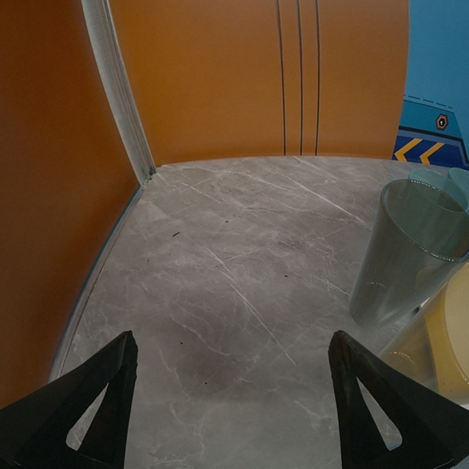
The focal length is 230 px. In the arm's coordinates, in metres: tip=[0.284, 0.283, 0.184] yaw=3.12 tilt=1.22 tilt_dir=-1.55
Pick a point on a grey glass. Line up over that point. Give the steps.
Grey glass: at (395, 262)
Where the gripper would land: (250, 383)
Gap right in the picture ≈ 0.105 m
Gap up in the picture ≈ 0.043 m
Picture right, in the arm's axes = (cos(yaw), sin(yaw)) = (cos(3.12), sin(3.12)) = (-1.000, 0.022)
Picture up, in the arm's axes = (-sin(yaw), cos(yaw)) = (-0.022, -1.000)
Move = gap right × picture right + gap up × picture up = 0.105 × (-1.000, 0.022) + 0.043 × (-0.022, -1.000) = (-0.106, -0.041) m
Target = tip + move = (0.284, 0.283) + (-0.106, -0.041) = (0.178, 0.242) m
Distance to move = √((-0.106)² + (-0.041)²) = 0.114 m
Already lined up (within 0.02 m)? 0.114 ≥ 0.02, so no
